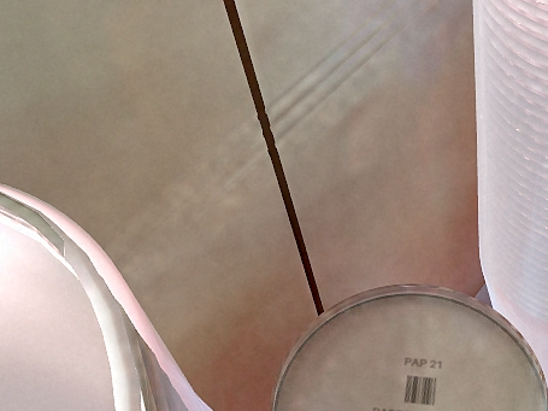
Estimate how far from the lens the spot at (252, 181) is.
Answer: 14.0 inches.
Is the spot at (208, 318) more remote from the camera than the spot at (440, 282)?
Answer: No.
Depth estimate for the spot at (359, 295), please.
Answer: 14.5 inches.
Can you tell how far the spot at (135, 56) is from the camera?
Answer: 11.0 inches.
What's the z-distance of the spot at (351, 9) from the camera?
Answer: 14.4 inches.
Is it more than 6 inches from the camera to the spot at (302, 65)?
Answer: Yes.
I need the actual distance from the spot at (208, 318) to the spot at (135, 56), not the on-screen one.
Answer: 5.7 inches.
